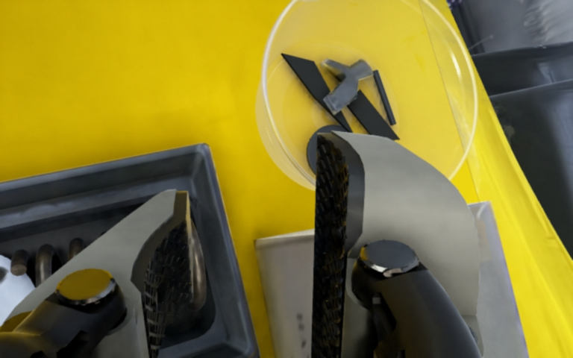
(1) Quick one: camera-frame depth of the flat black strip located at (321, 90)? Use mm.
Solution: 374 millimeters
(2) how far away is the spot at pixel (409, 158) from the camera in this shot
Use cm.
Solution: 9.3 centimeters
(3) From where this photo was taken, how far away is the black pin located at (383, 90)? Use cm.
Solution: 39.0 centimeters
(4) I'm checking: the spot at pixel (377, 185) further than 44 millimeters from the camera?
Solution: yes
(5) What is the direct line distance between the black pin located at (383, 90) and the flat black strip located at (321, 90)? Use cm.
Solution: 4.6 centimeters
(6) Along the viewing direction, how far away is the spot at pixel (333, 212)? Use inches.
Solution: 4.0 inches
